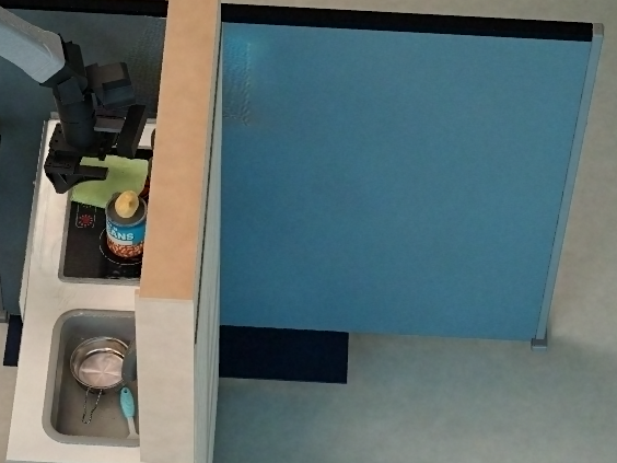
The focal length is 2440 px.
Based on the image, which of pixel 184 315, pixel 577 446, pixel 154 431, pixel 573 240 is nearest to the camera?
pixel 184 315

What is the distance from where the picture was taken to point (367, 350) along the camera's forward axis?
4578 mm

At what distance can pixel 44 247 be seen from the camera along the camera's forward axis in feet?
12.629

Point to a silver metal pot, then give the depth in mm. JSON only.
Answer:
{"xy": [102, 351], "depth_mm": 3814}

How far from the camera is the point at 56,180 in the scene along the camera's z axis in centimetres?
385.6

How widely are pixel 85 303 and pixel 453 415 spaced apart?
38.01 inches

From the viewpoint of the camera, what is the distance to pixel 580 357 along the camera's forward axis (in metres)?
4.586

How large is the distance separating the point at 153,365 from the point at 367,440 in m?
1.111

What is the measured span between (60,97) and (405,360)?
109.6 centimetres

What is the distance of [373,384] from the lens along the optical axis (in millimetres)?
4532

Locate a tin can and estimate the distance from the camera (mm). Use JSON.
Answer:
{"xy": [128, 240], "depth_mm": 3804}

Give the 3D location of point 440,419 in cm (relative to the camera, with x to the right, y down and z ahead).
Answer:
(24.3, 34.7, 449.0)

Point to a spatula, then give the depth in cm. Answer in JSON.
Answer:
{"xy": [127, 412], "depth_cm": 373.8}

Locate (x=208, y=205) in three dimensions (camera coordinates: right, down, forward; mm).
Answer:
(-146, -38, 3557)

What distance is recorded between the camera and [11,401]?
4.481m

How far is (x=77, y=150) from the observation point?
12.483 ft

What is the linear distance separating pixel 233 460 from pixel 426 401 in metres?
0.379

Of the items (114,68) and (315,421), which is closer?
(114,68)

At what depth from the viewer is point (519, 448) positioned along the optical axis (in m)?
4.459

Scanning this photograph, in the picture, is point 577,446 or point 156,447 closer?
point 156,447
